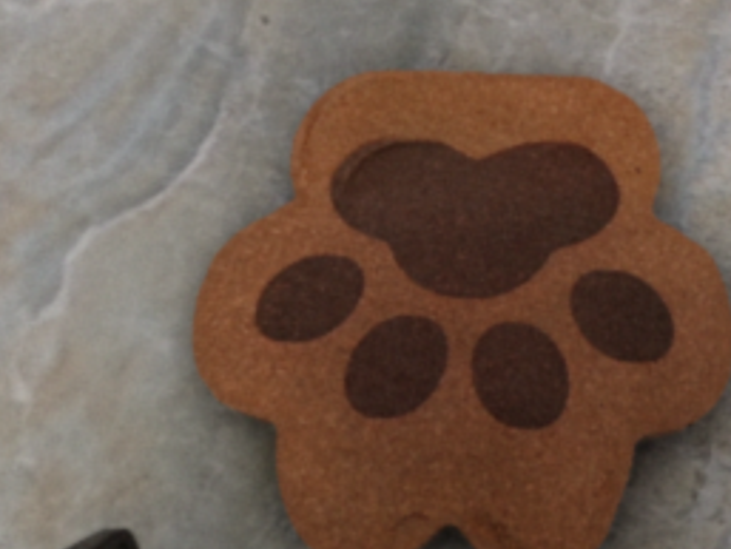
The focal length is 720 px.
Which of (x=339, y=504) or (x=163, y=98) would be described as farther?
(x=163, y=98)

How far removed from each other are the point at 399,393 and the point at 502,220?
0.047 metres

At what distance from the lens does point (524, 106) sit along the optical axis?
0.585 ft

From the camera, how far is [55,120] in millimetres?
210

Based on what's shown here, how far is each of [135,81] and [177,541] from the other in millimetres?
123

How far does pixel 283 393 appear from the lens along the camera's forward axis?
158 millimetres

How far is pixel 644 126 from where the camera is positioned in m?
0.170

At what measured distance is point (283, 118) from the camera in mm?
199

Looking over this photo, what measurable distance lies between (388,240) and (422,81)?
4.7 centimetres

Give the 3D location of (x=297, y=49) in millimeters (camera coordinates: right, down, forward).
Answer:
(-17, -62, 208)

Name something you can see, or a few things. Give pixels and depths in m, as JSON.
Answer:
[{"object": "brown paw shaped coaster", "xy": [510, 285], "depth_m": 0.159}]

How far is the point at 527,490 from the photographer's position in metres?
0.140

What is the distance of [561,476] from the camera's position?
5.49 inches

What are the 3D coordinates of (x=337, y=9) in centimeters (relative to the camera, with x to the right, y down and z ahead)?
(-0.7, -7.6, 21.2)

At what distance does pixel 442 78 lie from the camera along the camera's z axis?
7.34 inches

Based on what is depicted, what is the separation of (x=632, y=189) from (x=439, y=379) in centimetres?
6.5
